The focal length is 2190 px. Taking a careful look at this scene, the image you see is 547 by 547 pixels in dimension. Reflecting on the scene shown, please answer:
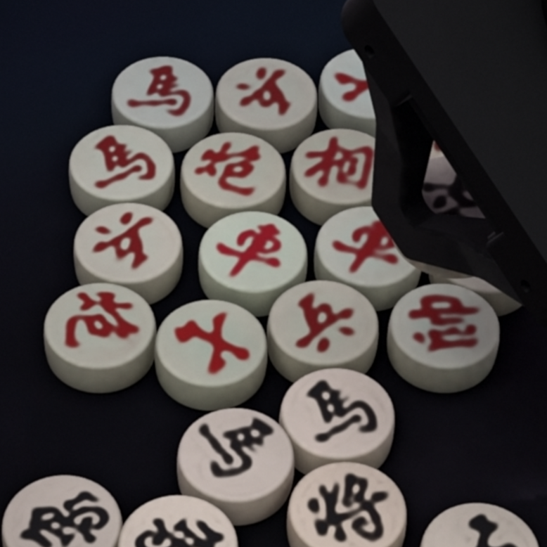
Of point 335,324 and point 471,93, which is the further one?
point 335,324

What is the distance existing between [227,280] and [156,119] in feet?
0.186

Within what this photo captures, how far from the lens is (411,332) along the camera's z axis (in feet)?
1.708

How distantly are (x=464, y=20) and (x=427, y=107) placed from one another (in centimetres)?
1.5

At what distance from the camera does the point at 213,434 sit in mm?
500

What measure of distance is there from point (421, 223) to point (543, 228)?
0.301 feet

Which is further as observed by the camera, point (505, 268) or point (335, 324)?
point (335, 324)

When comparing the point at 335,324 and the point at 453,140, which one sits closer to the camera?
the point at 453,140

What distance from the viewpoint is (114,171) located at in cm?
55.1

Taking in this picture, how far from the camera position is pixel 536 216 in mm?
342

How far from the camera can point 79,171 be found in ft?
1.807

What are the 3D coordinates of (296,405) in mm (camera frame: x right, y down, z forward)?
(5, 30, 506)

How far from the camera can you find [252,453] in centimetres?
49.7

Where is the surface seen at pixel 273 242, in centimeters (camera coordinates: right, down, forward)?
(0.0, -0.8, 53.8)

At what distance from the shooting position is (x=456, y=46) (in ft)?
1.133

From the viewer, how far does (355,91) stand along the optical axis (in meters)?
0.572

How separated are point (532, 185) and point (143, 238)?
20.7cm
